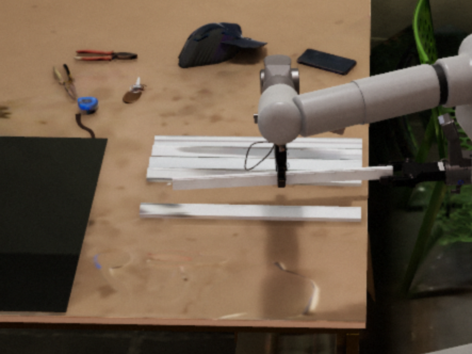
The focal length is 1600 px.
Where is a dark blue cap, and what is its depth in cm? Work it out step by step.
Pixel: (208, 39)
Endpoints: (216, 23), (224, 61)
Size in pixels = √((224 - 216)² + (61 - 23)²) = 39 px
Physical size ≈ 9.9 cm
Distance from the camera = focal length × physical size / size in pixels = 1600 × 9.9 / 39 = 406.2 cm
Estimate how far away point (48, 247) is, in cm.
348.8
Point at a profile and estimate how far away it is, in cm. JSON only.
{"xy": [194, 141], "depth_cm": 380.7}
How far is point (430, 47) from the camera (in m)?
4.429
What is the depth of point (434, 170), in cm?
362.6
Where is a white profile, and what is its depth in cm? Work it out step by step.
Pixel: (149, 209)
Endpoints: (139, 210), (361, 214)
Size in pixels = √((361 - 139)² + (214 - 210)²) = 222 px
Physical size ≈ 49.5 cm
Distance from the camera = focal length × physical size / size in pixels = 1600 × 49.5 / 222 = 356.8 cm
